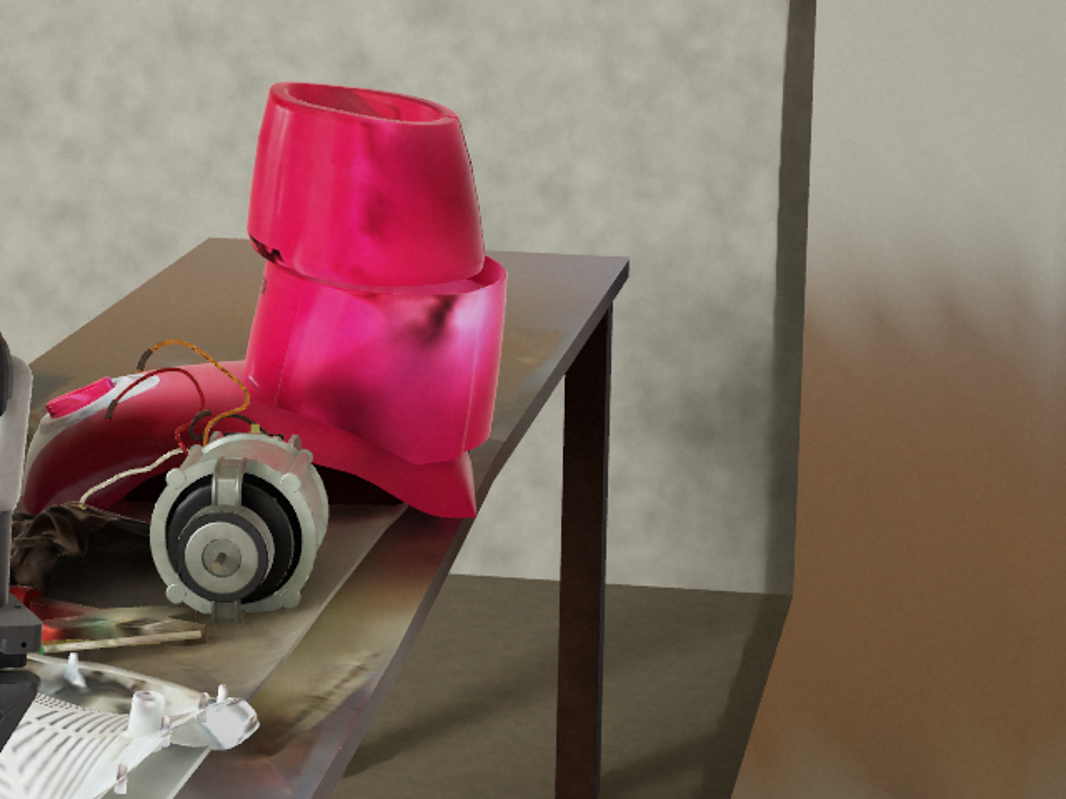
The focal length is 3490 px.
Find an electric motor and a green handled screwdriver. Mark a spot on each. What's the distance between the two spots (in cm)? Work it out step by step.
Electric motor: at (212, 510), depth ≈ 207.8 cm
Green handled screwdriver: at (169, 636), depth ≈ 204.4 cm
Difference in the image plane ≈ 7.7 cm
Depth difference = 207.8 − 204.4 = 3.4 cm
Total distance = √(difference in the image plane² + depth difference²) = √(7.7² + 3.4²) = 8.4 cm
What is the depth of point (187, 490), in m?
2.120
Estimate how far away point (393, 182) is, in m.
2.316
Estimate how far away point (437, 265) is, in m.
2.335
